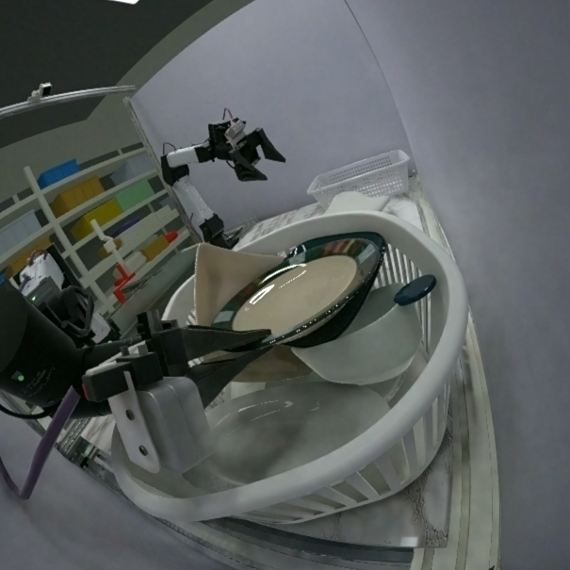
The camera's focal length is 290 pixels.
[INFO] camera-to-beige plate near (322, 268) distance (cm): 37.9
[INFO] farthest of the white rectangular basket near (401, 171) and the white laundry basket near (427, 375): white rectangular basket
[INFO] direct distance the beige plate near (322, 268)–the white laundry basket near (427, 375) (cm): 25.8
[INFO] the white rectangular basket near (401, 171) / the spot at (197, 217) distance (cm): 75.1
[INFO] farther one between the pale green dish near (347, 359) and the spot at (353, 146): spot at (353, 146)
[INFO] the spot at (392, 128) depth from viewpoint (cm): 93.5
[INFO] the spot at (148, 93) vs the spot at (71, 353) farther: spot at (148, 93)
